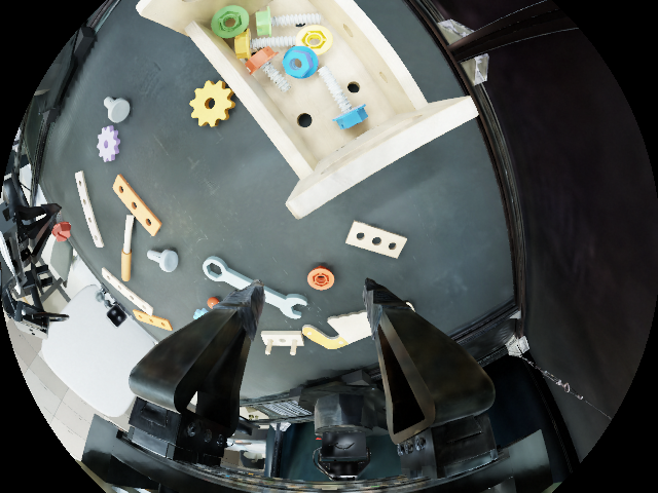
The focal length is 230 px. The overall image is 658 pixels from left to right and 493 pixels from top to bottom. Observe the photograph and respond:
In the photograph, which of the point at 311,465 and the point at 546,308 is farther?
the point at 311,465

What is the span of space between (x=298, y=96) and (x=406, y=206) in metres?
0.17

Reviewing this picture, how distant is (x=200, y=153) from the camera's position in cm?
22.4

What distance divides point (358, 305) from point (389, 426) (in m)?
0.26

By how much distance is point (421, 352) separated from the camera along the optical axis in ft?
0.20

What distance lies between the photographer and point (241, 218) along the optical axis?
0.27 meters

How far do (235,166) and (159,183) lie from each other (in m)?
0.12

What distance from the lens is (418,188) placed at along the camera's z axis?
0.24 m

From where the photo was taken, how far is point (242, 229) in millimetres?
272

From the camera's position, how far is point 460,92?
185mm

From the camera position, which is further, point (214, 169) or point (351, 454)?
point (351, 454)

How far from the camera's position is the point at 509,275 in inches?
12.02

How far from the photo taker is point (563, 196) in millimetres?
137

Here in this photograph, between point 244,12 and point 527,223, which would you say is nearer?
point 244,12

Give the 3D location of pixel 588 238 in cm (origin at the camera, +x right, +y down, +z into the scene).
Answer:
(25.1, -0.7, 11.7)

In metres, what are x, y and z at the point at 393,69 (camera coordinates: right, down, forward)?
(0.047, -0.129, 0.127)

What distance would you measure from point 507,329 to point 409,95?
1.688 feet
